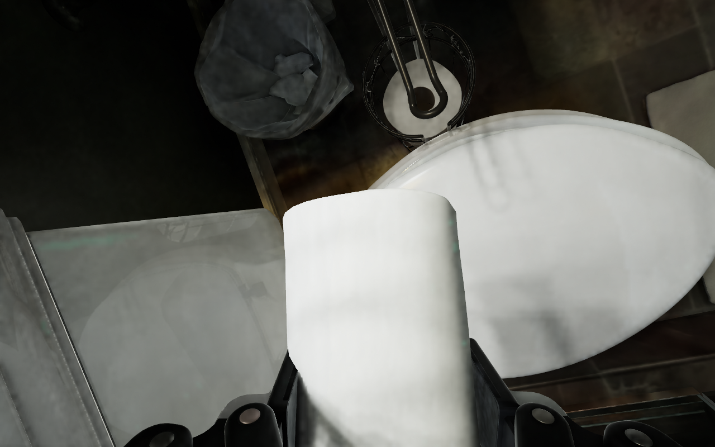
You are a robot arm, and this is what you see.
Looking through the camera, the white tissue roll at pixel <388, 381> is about 88 mm away.
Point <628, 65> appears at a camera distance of 704 mm.
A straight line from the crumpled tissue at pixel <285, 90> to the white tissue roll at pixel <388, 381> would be 751 mm long.
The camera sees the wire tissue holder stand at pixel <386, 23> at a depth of 240 mm.
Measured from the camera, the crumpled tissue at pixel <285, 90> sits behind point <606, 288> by 337 mm.
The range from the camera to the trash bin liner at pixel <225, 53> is 658 mm.
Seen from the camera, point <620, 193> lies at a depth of 379 mm.
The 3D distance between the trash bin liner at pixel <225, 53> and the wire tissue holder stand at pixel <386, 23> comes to 545 mm.
